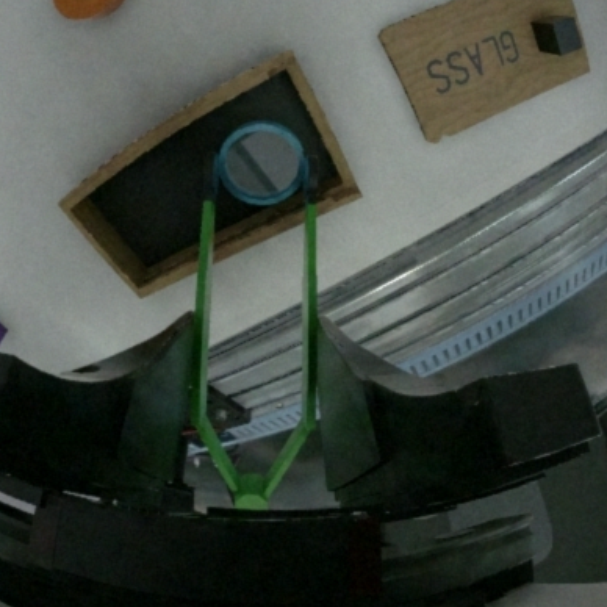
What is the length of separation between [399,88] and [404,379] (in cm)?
14.2

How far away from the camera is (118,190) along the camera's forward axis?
16.0 centimetres

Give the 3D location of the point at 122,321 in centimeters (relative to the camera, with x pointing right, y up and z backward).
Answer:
(-13.8, -1.6, -23.5)

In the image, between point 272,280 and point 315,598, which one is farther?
point 272,280

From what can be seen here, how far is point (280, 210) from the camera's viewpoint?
16.8 centimetres

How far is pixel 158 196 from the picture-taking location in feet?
0.544

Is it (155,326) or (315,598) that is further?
(155,326)

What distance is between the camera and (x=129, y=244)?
18.4cm

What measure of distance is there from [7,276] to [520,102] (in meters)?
0.376

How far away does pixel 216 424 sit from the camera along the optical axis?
32.3 cm

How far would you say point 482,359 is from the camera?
0.298 meters

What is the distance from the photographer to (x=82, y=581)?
0.022 meters

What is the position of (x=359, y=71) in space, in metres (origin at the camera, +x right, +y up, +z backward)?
(0.030, 0.110, -0.136)

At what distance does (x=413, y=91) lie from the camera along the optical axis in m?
0.140

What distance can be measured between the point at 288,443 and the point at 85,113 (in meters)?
0.196

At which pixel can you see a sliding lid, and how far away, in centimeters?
(493,61), 12.7 centimeters

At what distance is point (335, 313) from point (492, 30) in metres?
0.206

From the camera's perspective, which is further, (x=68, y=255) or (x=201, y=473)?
(x=201, y=473)
